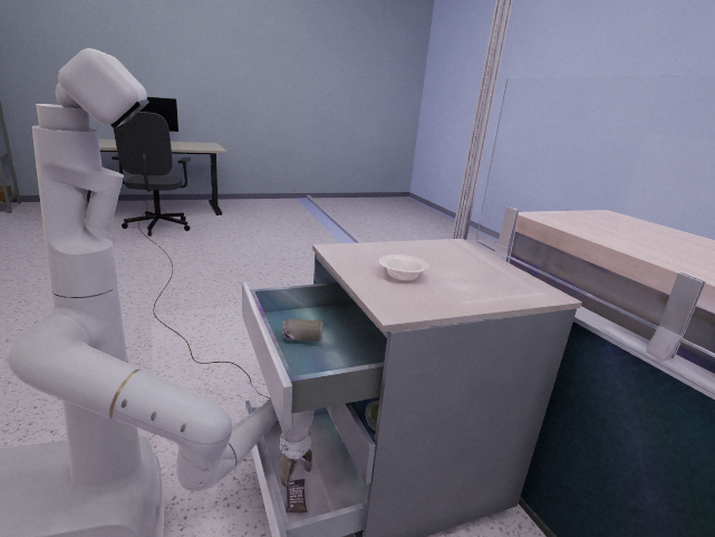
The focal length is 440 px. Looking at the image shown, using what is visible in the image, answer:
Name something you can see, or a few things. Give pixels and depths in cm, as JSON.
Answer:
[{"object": "snack bar", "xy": [299, 501], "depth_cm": 136.8}, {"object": "white bowl", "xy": [404, 264], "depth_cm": 138.9}, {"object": "can", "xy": [308, 327], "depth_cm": 132.7}]

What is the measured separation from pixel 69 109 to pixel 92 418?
734 mm

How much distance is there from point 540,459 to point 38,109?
1.75m

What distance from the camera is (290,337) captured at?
4.367ft

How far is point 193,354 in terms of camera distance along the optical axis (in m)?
2.37

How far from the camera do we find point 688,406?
1085 mm

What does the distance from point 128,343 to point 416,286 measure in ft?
6.15

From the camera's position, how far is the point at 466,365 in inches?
46.66

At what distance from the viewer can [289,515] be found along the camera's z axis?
52.62 inches

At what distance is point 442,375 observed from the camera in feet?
3.81

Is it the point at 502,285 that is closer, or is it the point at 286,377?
the point at 286,377

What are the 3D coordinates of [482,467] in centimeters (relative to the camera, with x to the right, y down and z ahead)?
(39.6, 63.4, 138.5)

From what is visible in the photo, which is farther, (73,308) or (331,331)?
(331,331)

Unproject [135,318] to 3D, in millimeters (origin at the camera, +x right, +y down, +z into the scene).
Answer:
(-1370, 316, 2673)

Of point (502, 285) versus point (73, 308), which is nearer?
point (73, 308)

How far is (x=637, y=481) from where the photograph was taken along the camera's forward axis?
3.991ft

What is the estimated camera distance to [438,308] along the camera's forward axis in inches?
45.27

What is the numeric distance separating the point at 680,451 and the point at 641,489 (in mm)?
180
